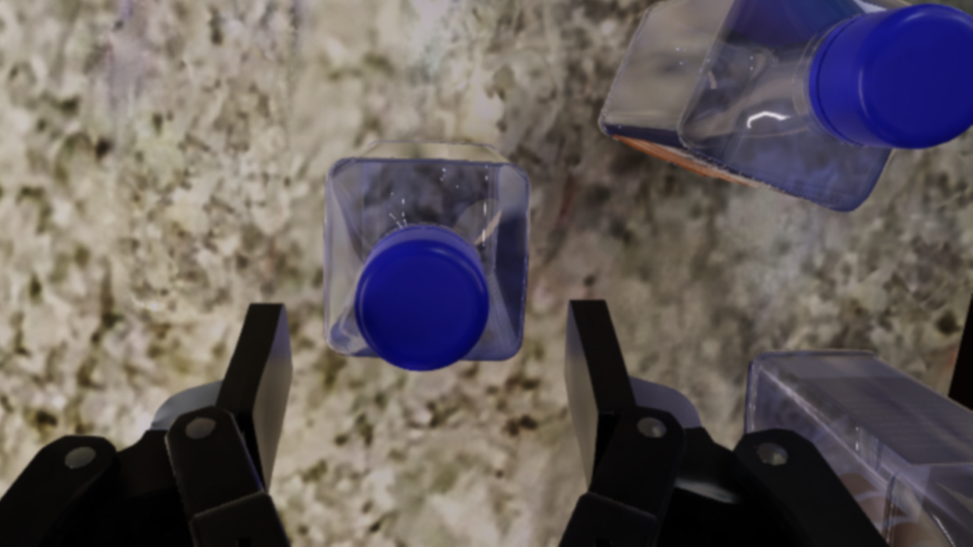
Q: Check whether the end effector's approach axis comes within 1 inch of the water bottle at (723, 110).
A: no
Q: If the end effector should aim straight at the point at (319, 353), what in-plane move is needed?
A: 2.1 inches to the left, then 4.9 inches down
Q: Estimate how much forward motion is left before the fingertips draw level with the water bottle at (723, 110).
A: 2.1 inches
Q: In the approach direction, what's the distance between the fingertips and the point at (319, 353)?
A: 5.8 inches
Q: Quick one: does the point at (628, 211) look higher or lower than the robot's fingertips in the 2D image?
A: higher
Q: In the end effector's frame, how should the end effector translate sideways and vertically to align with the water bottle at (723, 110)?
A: 3.1 inches to the right, then 1.2 inches up
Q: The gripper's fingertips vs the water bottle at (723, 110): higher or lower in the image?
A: lower
